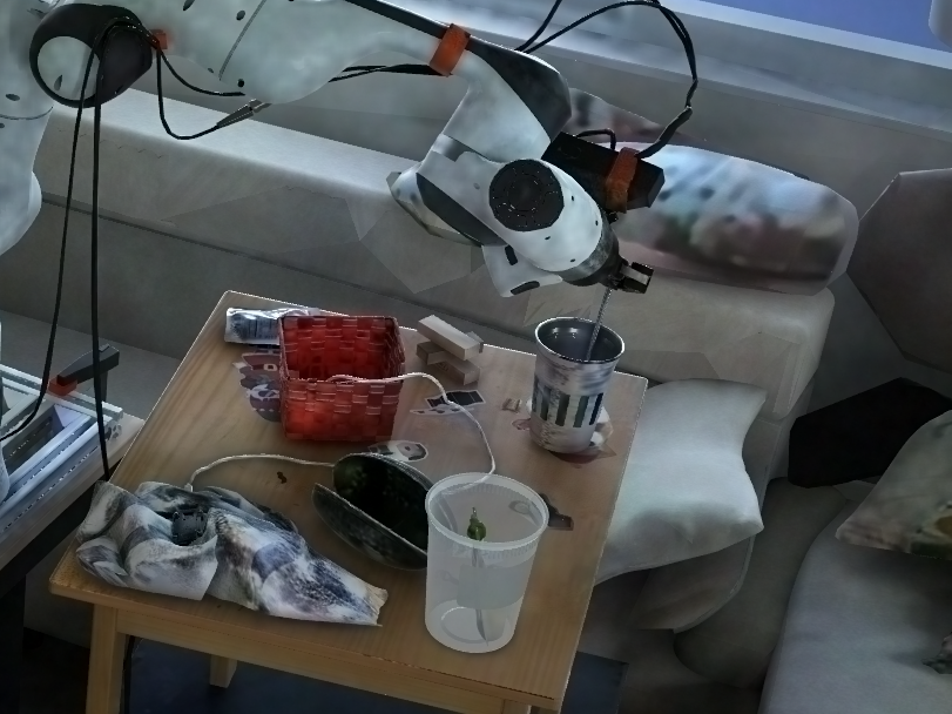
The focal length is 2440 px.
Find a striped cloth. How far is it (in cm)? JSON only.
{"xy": [136, 538], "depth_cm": 232.7}
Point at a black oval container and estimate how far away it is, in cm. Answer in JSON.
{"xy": [397, 529], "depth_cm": 245.8}
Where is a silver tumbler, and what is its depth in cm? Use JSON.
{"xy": [562, 349], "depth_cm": 264.8}
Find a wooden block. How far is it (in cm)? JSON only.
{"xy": [463, 342], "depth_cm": 272.4}
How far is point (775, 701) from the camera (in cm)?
311.8
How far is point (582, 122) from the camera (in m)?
3.876
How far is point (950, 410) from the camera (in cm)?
354.6
